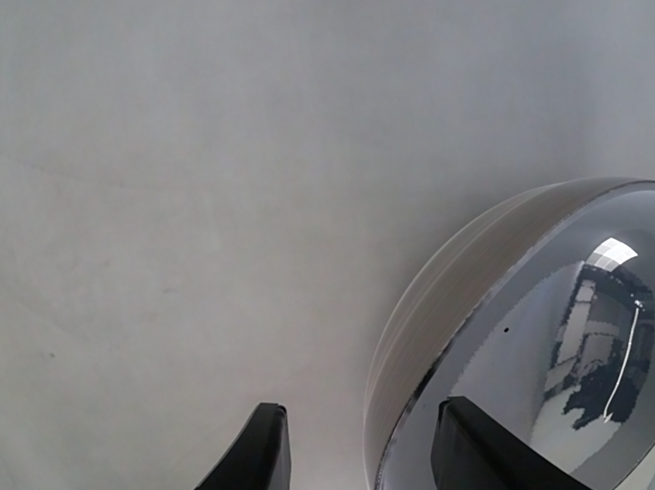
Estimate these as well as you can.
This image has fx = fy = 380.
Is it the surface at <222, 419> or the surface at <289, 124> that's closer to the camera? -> The surface at <289, 124>
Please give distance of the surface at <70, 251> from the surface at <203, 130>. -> 6.8 cm
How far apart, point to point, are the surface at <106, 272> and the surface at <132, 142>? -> 4.8 cm
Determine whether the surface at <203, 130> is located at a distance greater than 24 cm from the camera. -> No
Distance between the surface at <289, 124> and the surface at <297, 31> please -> 3.2 cm
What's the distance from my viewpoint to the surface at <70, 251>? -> 11.7 cm
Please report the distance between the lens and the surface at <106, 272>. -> 12.1 cm
